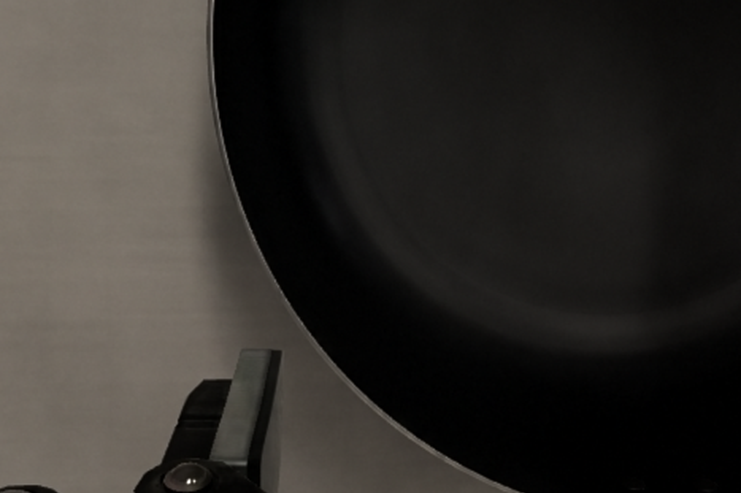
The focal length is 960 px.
* **pixel column 595, row 135 forward separation from fingertips along the gripper's axis:** 17 centimeters
* **side shift to align with pixel column 595, row 135:** Right: 5 centimeters
* **end effector tip to pixel column 610, row 192 distance:** 18 centimeters
